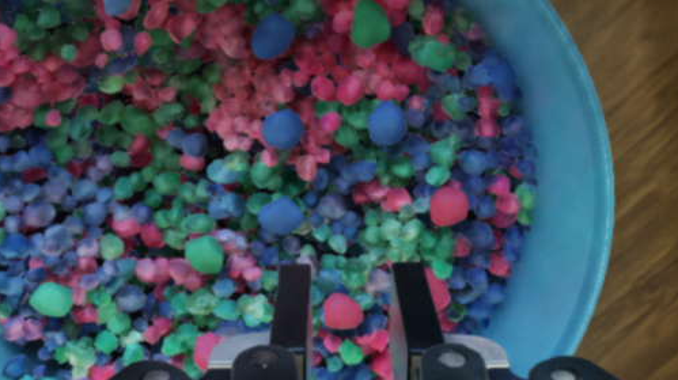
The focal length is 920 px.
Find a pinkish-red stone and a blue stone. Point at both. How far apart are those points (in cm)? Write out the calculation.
Pinkish-red stone: pixel (339, 303), depth: about 23.5 cm
Blue stone: pixel (385, 120), depth: about 22.0 cm
Offset in the image plane: about 4.8 cm
Depth offset = 23.5 - 22.0 = 1.5 cm
Total distance = sqrt(offset in the image plane^2 + depth offset^2) = sqrt(4.8^2 + 1.5^2) = 5.0 cm
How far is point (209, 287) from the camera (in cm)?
24.9
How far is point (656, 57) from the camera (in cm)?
26.3
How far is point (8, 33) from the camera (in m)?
0.211
